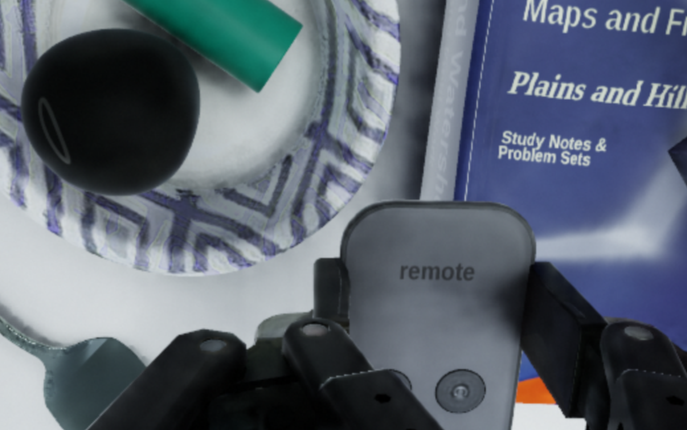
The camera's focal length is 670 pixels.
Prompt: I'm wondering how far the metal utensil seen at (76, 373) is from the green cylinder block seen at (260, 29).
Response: They're about 167 millimeters apart.

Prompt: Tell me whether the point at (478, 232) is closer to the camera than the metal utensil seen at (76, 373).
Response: yes

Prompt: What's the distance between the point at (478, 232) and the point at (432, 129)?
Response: Best guess: 105 millimeters.

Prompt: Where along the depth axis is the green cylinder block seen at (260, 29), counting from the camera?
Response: I'd say 222 millimeters.

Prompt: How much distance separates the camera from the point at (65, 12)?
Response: Roughly 244 millimeters.

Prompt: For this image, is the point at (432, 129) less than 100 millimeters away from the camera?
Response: no

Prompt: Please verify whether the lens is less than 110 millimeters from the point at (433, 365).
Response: no

